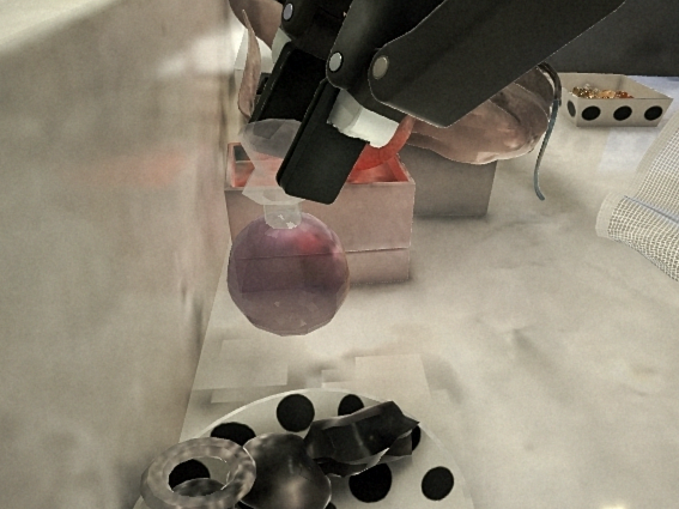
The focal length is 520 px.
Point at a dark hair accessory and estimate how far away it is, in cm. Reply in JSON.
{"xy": [265, 477], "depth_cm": 15.2}
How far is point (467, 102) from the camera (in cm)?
13.7
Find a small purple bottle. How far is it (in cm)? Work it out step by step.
Location: (272, 297)
Opposite edges: (227, 278), (349, 270)
Apparent span = √((349 - 227)² + (278 - 270)²) = 122 px
Actual span ≈ 4.5 cm
Depth = focal length × actual span / apparent span = 520 × 4.5 / 122 = 19.2 cm
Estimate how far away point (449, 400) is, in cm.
23.0
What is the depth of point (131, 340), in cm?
15.5
